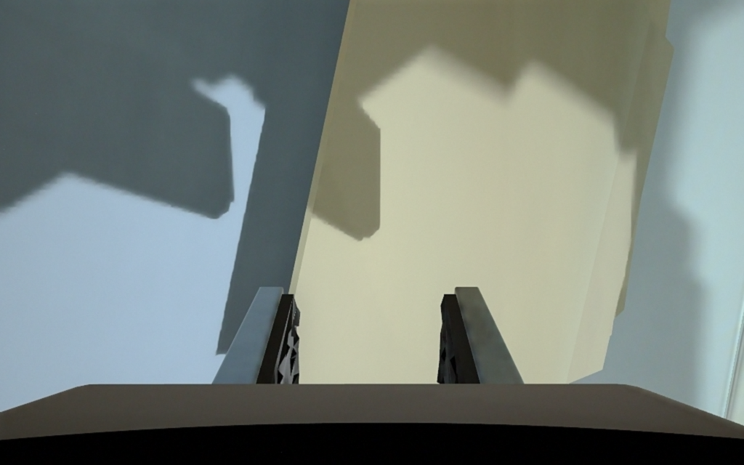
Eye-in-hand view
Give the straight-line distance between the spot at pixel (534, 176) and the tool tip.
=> Around 12.9 centimetres
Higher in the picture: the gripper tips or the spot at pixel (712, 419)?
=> The gripper tips
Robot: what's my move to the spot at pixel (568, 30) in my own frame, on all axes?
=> Right: 6.6 centimetres, up: 4.6 centimetres, forward: 13.1 centimetres
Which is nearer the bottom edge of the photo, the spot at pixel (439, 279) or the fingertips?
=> The fingertips
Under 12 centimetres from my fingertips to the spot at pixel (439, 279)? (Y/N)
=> Y
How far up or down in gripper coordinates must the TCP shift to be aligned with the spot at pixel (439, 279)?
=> Down: 1.6 centimetres
